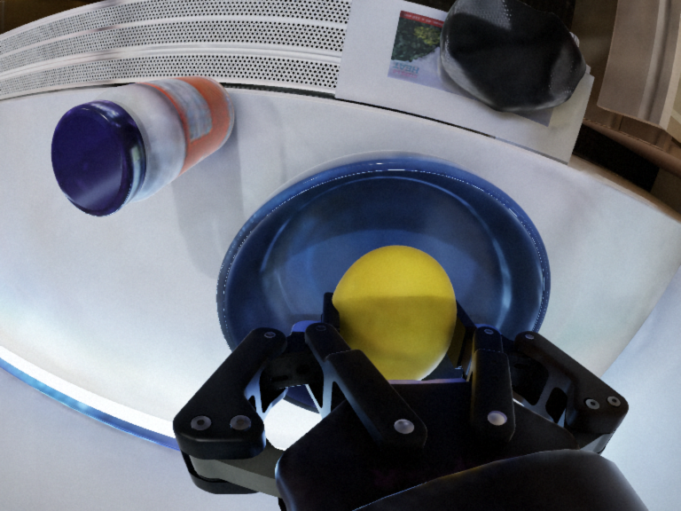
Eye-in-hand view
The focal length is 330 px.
I need the actual distance from the point at (589, 223) to the bottle @ (201, 113), not the on-screen one. In centimetres, please. ~26.8cm
Is the point at (371, 82) at a shallower depth than the bottle @ (201, 113)? nope
What distance separates the point at (589, 223) from the camera? In centimetres, please. ~20.0cm
Depth check: which is nearer the camera, the point at (346, 443) or the point at (176, 349)? the point at (346, 443)
Report the point-to-point distance between the point at (371, 82) and the point at (346, 443). In centimetres, please. ~33.1cm
How much greater is the camera distance to the point at (273, 498) than to the point at (544, 81)? In centimetres, please. ~5.2cm
